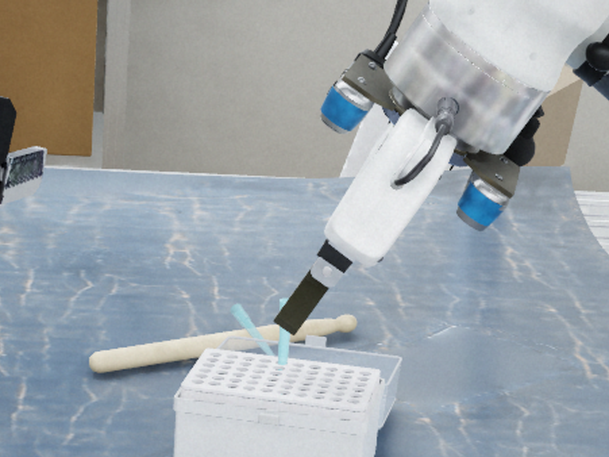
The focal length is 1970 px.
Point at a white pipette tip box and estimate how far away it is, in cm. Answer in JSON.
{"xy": [313, 400], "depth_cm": 116.5}
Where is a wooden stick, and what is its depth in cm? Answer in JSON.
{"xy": [120, 357], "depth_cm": 135.6}
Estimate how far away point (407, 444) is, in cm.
127.1
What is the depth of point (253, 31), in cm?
309.9
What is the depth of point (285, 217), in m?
1.790
